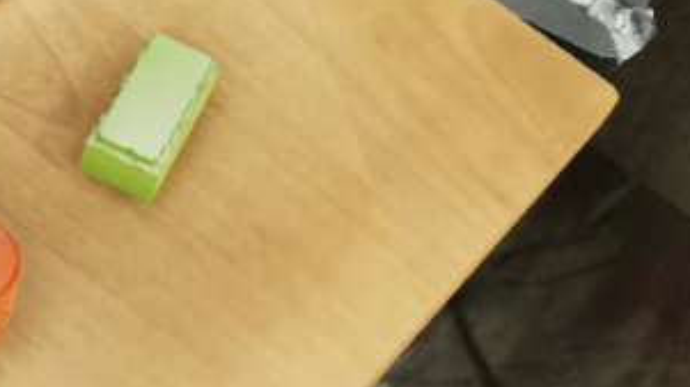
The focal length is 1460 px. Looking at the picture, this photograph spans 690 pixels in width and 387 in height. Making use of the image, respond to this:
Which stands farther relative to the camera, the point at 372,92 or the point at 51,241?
the point at 372,92

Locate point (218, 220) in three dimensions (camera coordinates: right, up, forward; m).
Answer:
(-0.050, -0.011, 0.581)

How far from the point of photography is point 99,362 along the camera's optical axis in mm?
535

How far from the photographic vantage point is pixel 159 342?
54.6cm

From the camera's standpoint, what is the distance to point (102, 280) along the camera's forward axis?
55.3 cm

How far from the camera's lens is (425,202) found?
0.612m

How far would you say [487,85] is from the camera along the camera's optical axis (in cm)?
65.5

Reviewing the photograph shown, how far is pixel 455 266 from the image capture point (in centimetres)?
59.9

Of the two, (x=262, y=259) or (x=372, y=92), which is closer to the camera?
(x=262, y=259)

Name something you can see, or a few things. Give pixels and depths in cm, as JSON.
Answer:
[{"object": "green brick", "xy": [157, 136], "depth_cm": 56.5}]

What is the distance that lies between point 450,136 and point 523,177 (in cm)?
3.6

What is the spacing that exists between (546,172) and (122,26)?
193 millimetres

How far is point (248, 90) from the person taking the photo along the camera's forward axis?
62.0 cm

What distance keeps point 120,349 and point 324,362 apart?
3.06 inches

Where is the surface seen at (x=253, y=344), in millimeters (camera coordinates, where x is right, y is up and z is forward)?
(-35, -57, 556)

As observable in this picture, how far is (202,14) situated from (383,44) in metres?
0.082

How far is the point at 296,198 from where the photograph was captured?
0.597 metres
